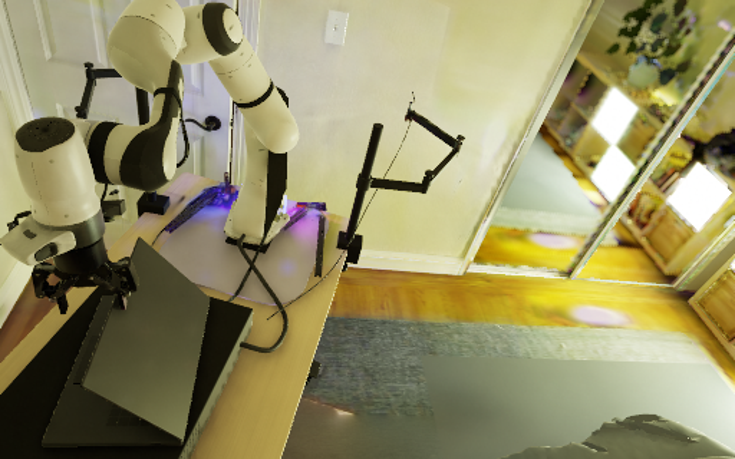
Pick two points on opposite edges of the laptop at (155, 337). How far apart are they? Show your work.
Real size ≈ 35.1 cm
Opposite edges: (110, 445), (182, 273)
Size in the image = √((182 − 110)² + (445 − 273)²) = 186 px
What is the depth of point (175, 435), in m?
0.83
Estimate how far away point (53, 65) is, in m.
1.79
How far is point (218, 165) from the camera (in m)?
2.04
